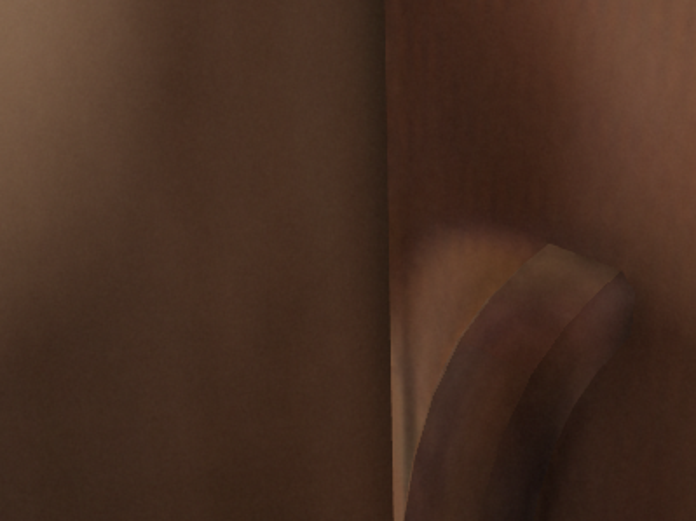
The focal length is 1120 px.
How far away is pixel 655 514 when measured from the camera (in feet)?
0.324

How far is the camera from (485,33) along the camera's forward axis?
0.320 ft

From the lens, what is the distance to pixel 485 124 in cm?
10.1

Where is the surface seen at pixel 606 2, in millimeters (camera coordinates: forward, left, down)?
(87, -20, -20)

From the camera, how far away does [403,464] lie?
127 millimetres

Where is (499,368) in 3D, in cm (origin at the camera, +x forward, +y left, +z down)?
(9.1, -1.2, 0.9)

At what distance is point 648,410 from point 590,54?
3.1cm

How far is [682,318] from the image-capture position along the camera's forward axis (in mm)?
90

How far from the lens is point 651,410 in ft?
0.313

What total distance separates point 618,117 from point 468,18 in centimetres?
1.8

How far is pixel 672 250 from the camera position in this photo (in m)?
0.089

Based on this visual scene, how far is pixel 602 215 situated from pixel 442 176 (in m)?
0.019

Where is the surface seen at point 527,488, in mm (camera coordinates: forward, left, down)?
(91, -15, 19)

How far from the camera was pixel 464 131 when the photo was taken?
0.103 m

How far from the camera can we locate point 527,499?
92mm
